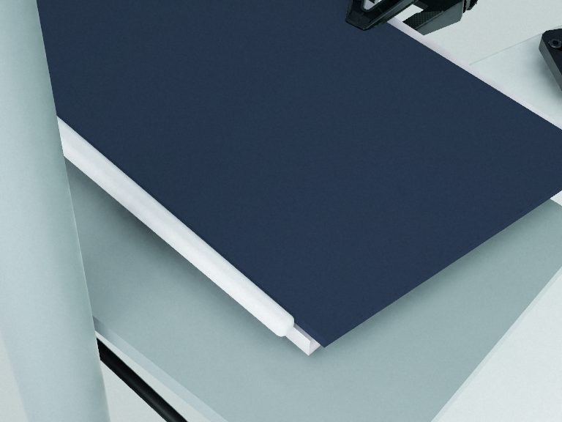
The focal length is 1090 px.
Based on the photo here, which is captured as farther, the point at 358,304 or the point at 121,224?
the point at 121,224

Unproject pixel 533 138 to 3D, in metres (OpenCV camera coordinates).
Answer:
(0.135, -0.039, 0.586)

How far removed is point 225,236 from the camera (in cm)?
52.0

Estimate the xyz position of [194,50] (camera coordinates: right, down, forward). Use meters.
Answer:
(-0.048, -0.089, 0.606)

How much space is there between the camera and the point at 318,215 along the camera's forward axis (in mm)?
534

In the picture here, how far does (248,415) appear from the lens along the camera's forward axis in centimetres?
48.1

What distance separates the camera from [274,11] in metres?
0.636

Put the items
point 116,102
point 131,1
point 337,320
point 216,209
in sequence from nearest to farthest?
point 337,320, point 216,209, point 116,102, point 131,1

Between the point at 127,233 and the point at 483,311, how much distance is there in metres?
0.179

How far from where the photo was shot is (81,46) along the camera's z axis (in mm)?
599

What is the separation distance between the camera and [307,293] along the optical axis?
0.502 metres

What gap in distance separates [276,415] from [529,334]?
24.3cm

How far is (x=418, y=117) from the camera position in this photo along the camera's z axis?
1.929 feet

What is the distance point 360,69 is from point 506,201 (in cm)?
11.6

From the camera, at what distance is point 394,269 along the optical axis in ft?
1.695

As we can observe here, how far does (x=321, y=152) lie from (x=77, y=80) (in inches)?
5.37

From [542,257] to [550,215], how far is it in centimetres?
3.1

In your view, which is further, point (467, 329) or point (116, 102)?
point (116, 102)

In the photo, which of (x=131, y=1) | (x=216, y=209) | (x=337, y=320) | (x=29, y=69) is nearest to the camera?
(x=29, y=69)

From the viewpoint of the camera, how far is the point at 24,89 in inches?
13.92

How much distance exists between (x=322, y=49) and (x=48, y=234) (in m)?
0.253

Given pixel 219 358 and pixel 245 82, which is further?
pixel 245 82

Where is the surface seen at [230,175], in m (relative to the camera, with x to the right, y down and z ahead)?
(-0.025, -0.018, 0.546)
